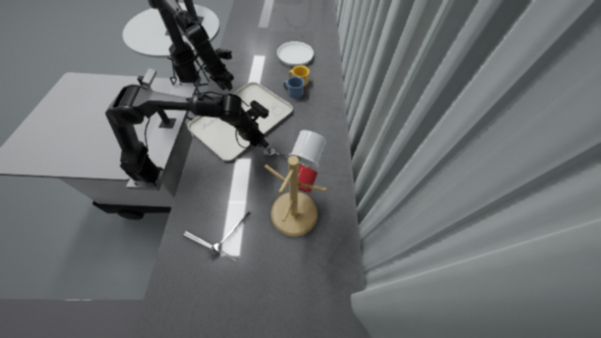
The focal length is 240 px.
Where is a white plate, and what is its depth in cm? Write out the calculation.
Position in the image: (287, 53)
Opposite edges: (277, 53), (313, 53)
Size in pixels = 313 - 277 = 36 px
Real size ≈ 18.2 cm
Distance from the camera = focal length · real size / size in pixels = 240 · 18.2 / 36 = 121.3 cm
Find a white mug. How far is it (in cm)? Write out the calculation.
Position in the image: (306, 146)
Opposite edges: (295, 143), (322, 152)
Size in pixels = √((322 - 295)² + (152 - 143)²) = 28 px
Real size ≈ 6.4 cm
Distance from the camera = focal length · real size / size in pixels = 240 · 6.4 / 28 = 54.9 cm
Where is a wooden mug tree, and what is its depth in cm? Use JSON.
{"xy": [296, 209], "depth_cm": 74.3}
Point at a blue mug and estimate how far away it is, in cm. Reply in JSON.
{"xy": [296, 93], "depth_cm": 104.0}
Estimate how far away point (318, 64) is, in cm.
119.3
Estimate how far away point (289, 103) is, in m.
1.052
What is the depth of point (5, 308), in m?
0.644
